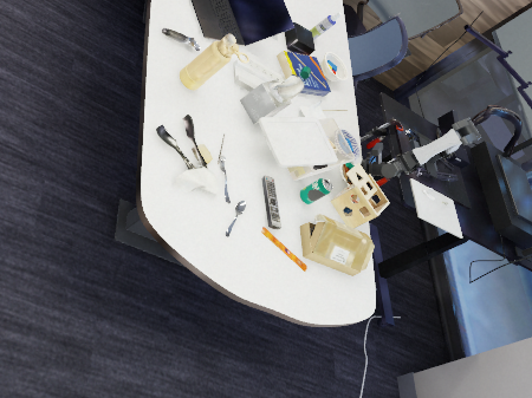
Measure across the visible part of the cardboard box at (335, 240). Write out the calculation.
Physical size ≈ 16.3 cm
Opposite edges: (325, 265), (342, 223)
Size in pixels = √((342 - 325)² + (265 - 223)²) = 45 px
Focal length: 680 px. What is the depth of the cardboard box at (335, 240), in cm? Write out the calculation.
Distance = focal length · physical size / size in pixels = 680 · 16.3 / 45 = 246.3 cm
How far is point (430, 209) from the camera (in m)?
2.85
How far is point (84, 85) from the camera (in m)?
3.20
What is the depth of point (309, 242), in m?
2.41
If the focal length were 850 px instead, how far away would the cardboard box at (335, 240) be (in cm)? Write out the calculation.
Distance = focal length · physical size / size in pixels = 850 · 16.3 / 45 = 307.9 cm
